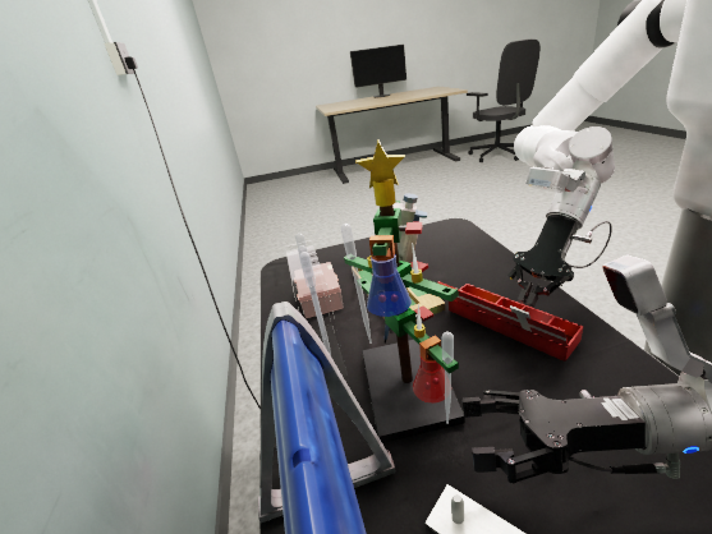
> Assess if the red box seen at column 560, row 336 is at a larger distance from the camera than the star seen at column 382, row 184.
yes
> Looking at this photo, what's the depth of the surface at column 118, row 205 (mm)?
998
> How far away from the viewer does the green block seen at column 409, row 318 sit (mm)?
489
> How far back is the surface at column 118, row 4 relative to the surface at column 142, row 206, as seen by the camera (mm)?
240
> Please compute the straight-line distance between the star seen at column 382, row 184 and the green block seen at column 409, row 318. Answer in mm.
186
> Could you check which is nearer to the camera, the surface at column 661, row 353 or the surface at column 596, row 478?
surface at column 661, row 353
> Farther one, the surface at column 138, row 73 or the surface at column 557, row 524?
surface at column 138, row 73
